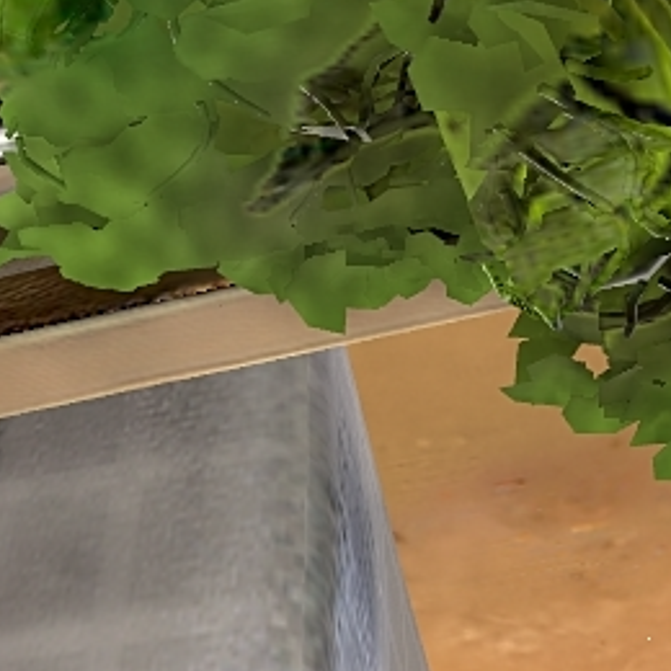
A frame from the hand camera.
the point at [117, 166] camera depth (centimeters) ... 27.8
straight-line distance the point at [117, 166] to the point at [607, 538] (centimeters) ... 143.7
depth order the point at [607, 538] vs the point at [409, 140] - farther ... point at [607, 538]
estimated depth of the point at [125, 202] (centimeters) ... 28.6
